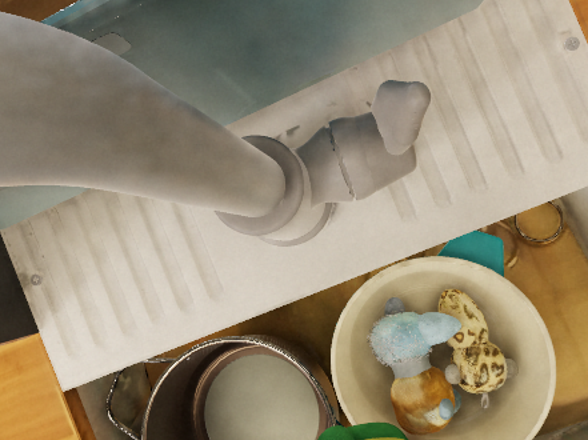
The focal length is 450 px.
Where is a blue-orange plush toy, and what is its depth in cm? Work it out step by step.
Pixel: (412, 383)
Opposite edges: (414, 312), (414, 434)
Size in pixels = 434 - 312 = 122 px
Real size ≈ 7.6 cm
Depth = focal length · real size / size in pixels = 450 · 7.6 / 122 = 28.0 cm
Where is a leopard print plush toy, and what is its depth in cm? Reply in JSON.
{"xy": [468, 371], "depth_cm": 27.6}
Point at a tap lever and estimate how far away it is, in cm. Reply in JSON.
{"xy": [384, 154], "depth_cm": 16.9}
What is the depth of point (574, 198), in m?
0.287
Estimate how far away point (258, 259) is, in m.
0.240
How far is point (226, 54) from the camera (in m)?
0.121
